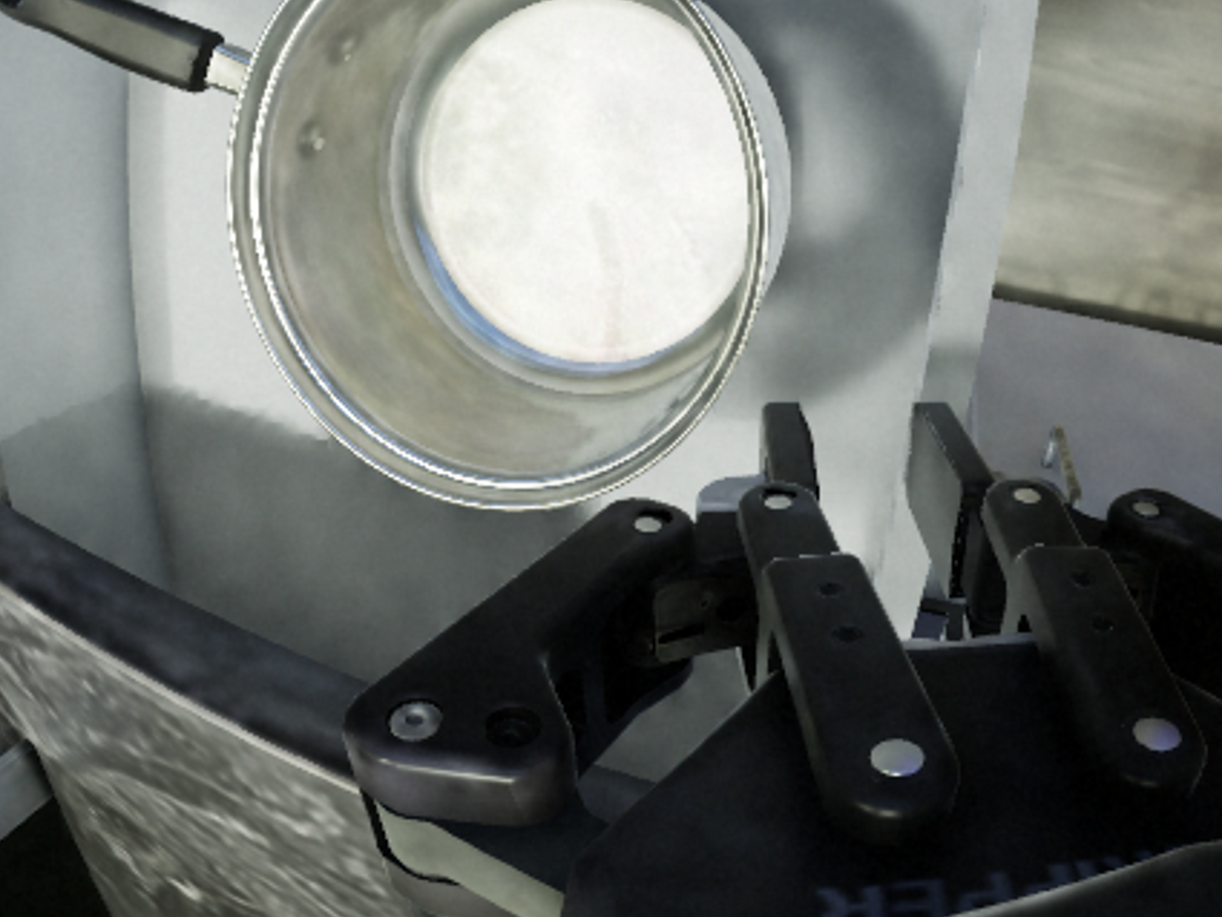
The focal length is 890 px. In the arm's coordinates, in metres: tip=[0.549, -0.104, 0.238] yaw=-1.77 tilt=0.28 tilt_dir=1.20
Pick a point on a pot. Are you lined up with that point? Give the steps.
Pot: pixel (452, 176)
Spot straight below the gripper: (899, 292)
Offset right in the picture ≈ -0.169 m
Offset up in the picture ≈ 0.036 m
Picture right, in the arm's axes = (cos(yaw), sin(yaw)) = (cos(-1.77), sin(-1.77)) = (-0.198, -0.980)
Picture up, in the arm's axes = (-sin(yaw), cos(yaw)) = (0.980, -0.198)
Move = offset right · picture right + offset up · picture up = -0.169 · (-0.198, -0.980) + 0.036 · (0.980, -0.198) = (0.069, 0.158) m
New position = tip + move = (0.549, -0.104) + (0.069, 0.158) = (0.618, 0.054) m
Distance to move = √(0.069² + 0.158²) = 0.172 m
Lined up (within 0.02 m)? 0.172 ≥ 0.02, so no
